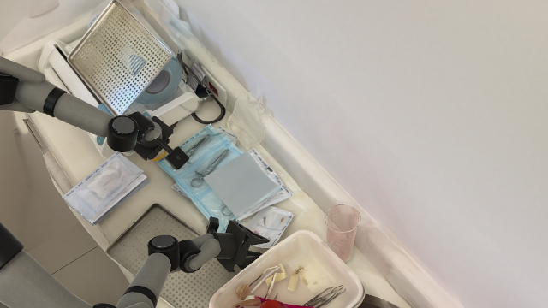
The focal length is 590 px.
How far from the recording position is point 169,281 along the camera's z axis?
1368 mm

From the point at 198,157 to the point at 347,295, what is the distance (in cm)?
53.5

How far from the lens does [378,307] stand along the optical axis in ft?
4.336

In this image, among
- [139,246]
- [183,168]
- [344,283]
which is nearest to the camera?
[344,283]

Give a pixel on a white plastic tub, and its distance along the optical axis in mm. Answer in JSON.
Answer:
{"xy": [298, 245], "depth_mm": 1376}

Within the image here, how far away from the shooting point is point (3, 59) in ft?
4.067

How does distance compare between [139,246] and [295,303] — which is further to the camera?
[139,246]

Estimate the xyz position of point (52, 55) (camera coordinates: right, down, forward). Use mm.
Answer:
(-635, -284, 1702)

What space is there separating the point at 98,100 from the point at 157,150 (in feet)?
0.808

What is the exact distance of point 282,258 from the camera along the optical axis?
53.87 inches

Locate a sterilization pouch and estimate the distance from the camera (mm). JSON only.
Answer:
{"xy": [252, 179], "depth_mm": 1513}

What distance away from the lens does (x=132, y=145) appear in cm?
130.2

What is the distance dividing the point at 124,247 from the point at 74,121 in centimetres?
33.7

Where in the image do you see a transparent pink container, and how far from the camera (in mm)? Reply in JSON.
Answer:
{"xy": [342, 248], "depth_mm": 1323}

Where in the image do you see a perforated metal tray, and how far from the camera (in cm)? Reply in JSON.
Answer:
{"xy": [69, 58], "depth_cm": 166.3}

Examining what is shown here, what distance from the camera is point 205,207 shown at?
1.472 m

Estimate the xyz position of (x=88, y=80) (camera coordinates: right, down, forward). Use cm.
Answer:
(-50.3, -19.9, 161.2)

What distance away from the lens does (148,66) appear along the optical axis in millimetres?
1531

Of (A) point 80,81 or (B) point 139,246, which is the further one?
(A) point 80,81

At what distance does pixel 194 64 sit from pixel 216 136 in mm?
228

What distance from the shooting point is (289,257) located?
54.23 inches
